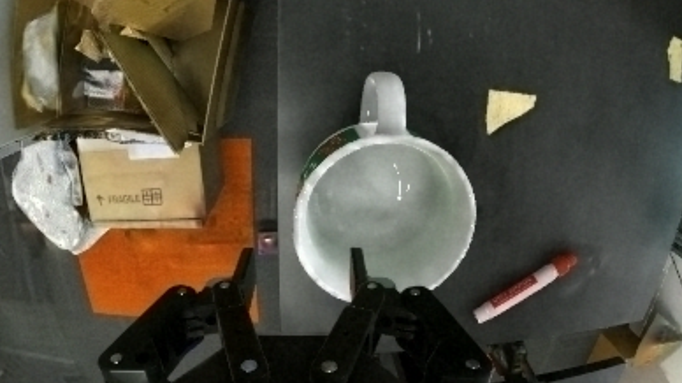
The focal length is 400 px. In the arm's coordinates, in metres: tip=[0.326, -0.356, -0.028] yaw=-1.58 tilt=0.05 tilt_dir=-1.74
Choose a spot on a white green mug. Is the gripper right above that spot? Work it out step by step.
White green mug: pixel (412, 201)
Going straight down, the gripper lands at: (302, 234)
Offset right in the image ≈ 0.092 m
Offset up in the image ≈ -0.006 m (measured parallel to the ground, though from here the point appears above the landing spot)
Image right, in the arm's axes = (cos(yaw), sin(yaw)) = (cos(-1.58), sin(-1.58)) = (-0.009, -1.000)
Image up, in the arm's axes = (-sin(yaw), cos(yaw)) = (1.000, -0.009)
Move = offset right * image right + offset up * image up = 0.092 * (-0.009, -1.000) + (-0.006) * (1.000, -0.009) = (-0.007, -0.092) m
Goal = tip + move = (0.326, -0.356) + (-0.007, -0.092) = (0.319, -0.448) m
Distance to move = sqrt((-0.007)^2 + (-0.092)^2) = 0.092 m
Lined up (within 0.02 m)? 0.092 >= 0.02, so no
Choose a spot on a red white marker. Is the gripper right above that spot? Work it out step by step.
Red white marker: pixel (512, 299)
Going straight down, the gripper lands at: (302, 234)
Offset right in the image ≈ 0.209 m
Offset up in the image ≈ -0.110 m
Image right, in the arm's axes = (cos(yaw), sin(yaw)) = (cos(-1.58), sin(-1.58)) = (-0.009, -1.000)
Image up, in the arm's axes = (-sin(yaw), cos(yaw)) = (1.000, -0.009)
Move = offset right * image right + offset up * image up = 0.209 * (-0.009, -1.000) + (-0.110) * (1.000, -0.009) = (-0.112, -0.208) m
Goal = tip + move = (0.326, -0.356) + (-0.112, -0.208) = (0.214, -0.564) m
Distance to move = sqrt((-0.112)^2 + (-0.208)^2) = 0.236 m
Lined up (within 0.02 m)? 0.236 >= 0.02, so no
